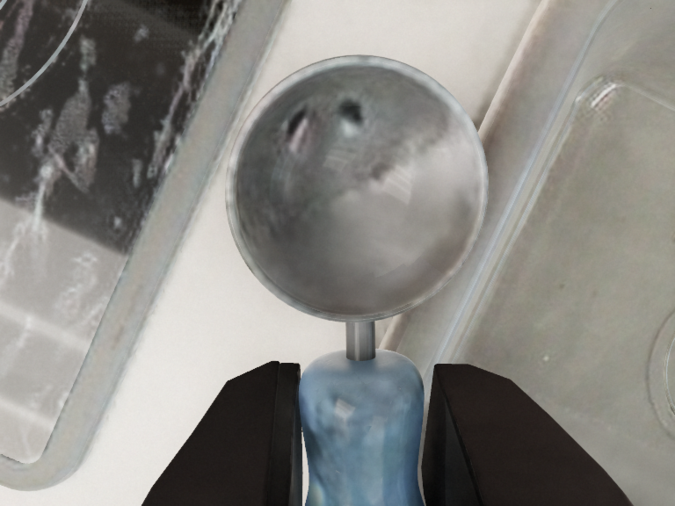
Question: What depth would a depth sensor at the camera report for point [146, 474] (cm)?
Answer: 12.8cm.

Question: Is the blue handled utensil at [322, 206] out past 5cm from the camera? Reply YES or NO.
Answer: YES.

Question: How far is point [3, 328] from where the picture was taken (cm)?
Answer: 12.2cm.

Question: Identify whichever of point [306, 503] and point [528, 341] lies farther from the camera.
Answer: Point [528, 341].

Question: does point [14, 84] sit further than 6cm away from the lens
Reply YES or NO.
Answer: YES.

